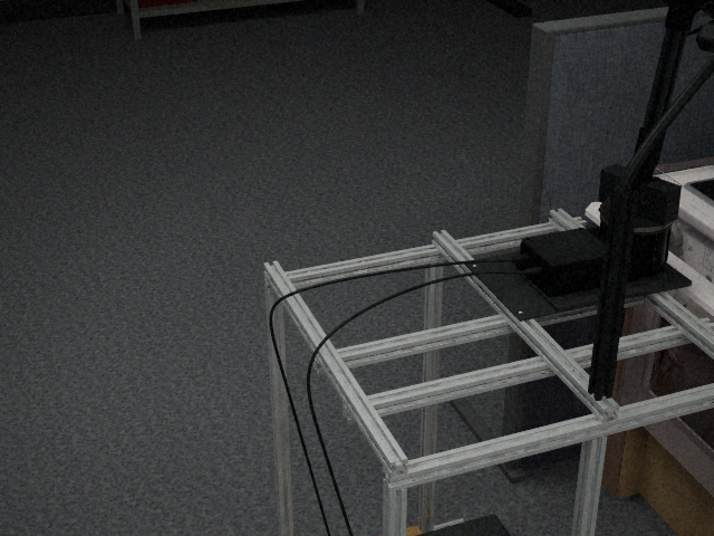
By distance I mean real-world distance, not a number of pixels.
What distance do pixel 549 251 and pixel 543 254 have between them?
10mm

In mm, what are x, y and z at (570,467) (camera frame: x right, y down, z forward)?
(416, 388, 2111)

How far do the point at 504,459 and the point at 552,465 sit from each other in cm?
97.8

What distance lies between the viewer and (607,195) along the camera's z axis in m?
1.46

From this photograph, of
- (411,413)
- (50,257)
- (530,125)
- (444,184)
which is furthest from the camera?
(444,184)

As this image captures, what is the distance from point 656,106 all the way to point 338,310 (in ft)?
4.42

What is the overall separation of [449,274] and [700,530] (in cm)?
106.7

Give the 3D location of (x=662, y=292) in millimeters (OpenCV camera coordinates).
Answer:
(401, 31, 1423)

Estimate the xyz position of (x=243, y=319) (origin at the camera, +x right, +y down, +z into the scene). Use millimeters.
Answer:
(-271, 124, 2593)

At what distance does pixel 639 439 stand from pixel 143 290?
1.31 m

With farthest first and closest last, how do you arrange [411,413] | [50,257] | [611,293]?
[50,257], [411,413], [611,293]

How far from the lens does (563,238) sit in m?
1.45

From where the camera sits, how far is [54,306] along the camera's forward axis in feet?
8.70

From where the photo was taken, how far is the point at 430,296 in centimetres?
160.6

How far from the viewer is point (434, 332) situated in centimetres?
138.2

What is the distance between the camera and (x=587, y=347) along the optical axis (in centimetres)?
134.5

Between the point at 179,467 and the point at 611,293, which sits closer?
the point at 611,293

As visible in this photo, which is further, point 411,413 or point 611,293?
point 411,413

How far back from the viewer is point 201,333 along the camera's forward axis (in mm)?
2542

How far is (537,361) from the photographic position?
1.33 m

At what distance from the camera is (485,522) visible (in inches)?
57.99

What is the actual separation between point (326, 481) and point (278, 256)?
91.8 cm

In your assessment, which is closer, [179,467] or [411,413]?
[179,467]
